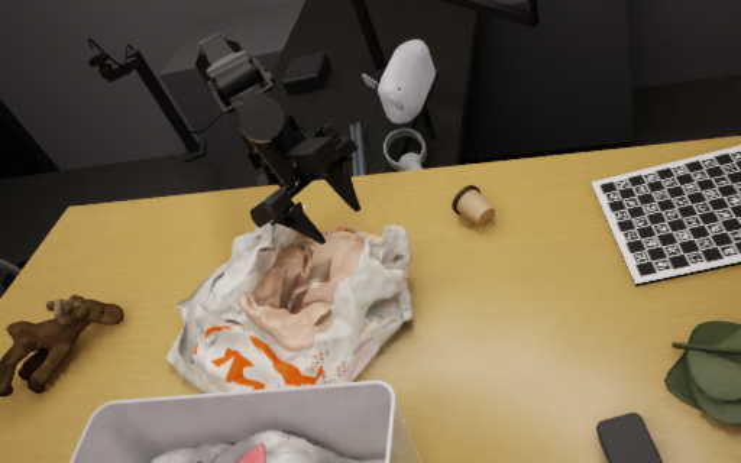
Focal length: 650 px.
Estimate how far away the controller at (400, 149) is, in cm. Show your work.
True size ~ 9.6 cm
Edges: (383, 149), (426, 149)
Size in pixels = 426 - 383 = 43 px
Distance = focal length * true size / size in pixels = 650 * 9.6 / 43 = 145.1 cm
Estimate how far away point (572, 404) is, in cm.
77.3
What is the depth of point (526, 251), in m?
0.962
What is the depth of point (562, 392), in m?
0.787
